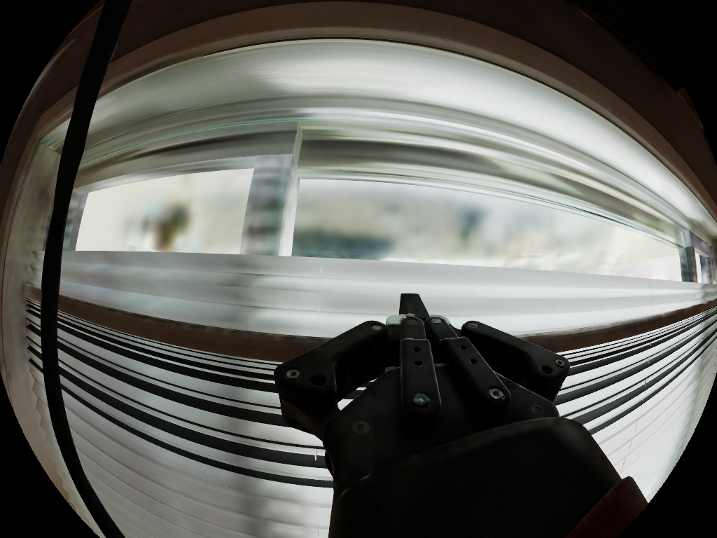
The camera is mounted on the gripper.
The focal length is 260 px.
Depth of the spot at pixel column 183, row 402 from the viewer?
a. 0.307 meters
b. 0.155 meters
b
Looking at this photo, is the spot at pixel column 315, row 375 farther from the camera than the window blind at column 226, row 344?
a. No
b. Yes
a
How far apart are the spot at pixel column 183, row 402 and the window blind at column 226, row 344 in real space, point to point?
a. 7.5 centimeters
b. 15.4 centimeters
a
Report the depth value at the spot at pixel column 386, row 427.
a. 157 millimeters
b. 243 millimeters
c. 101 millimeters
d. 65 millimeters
d
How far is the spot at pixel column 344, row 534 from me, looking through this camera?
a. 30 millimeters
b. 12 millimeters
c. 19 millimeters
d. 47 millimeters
a
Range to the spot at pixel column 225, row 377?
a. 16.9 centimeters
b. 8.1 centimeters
a
